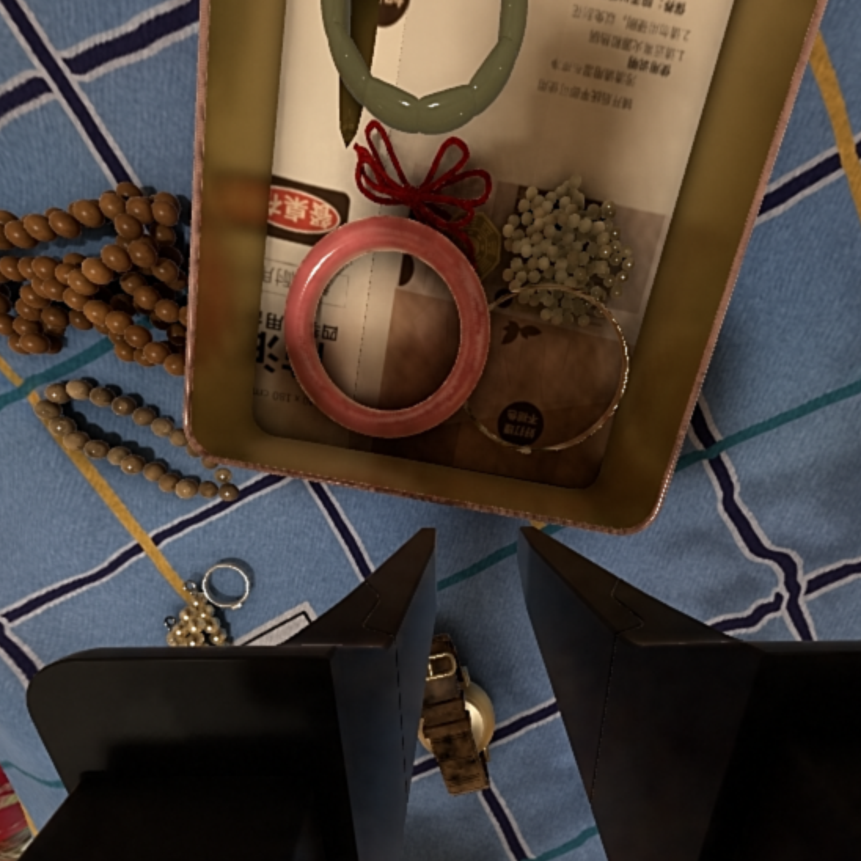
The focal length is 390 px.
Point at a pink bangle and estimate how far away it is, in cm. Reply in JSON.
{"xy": [415, 233], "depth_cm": 13.4}
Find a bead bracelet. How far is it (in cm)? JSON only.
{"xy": [124, 409], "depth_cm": 16.2}
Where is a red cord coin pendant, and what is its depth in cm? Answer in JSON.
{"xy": [475, 238], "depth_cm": 14.9}
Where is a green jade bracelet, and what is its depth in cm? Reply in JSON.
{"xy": [343, 49], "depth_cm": 12.6}
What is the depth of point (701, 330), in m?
0.121
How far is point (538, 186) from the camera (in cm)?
14.8
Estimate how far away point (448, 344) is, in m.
0.160
